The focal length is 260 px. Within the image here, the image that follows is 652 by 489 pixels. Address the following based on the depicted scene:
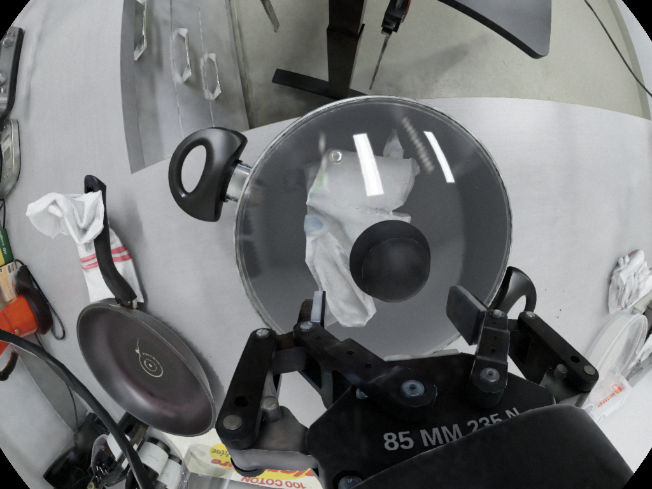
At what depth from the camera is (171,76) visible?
45.1cm

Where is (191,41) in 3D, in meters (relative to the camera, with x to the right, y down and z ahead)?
(-0.387, -0.586, 0.537)

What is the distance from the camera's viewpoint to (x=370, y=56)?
1.028 m

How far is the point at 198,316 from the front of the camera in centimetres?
35.8

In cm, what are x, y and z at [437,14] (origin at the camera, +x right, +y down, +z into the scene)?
(58.4, -121.1, 93.0)

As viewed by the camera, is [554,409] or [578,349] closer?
[554,409]

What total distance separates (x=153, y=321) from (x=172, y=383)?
6.42 inches

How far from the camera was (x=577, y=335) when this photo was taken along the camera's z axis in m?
0.367

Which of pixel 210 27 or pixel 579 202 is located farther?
pixel 210 27

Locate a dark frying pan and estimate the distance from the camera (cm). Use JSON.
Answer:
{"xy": [157, 369], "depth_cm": 38.7}

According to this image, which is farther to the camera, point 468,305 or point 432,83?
point 432,83

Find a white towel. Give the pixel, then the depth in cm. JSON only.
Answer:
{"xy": [69, 221], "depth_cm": 17.6}

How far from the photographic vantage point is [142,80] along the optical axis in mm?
350

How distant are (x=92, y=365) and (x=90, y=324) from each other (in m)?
0.106

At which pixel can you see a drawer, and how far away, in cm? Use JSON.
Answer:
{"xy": [214, 50], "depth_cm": 70.1}

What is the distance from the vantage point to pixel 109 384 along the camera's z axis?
1.217 ft

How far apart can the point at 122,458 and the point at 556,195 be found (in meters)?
0.973

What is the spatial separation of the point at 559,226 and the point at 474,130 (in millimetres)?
222

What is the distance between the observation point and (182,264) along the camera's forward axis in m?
0.336

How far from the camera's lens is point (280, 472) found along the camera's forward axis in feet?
1.583

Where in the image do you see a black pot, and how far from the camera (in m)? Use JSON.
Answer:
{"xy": [206, 198], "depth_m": 0.202}

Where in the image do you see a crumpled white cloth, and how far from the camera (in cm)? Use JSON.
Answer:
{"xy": [619, 280], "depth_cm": 30.0}
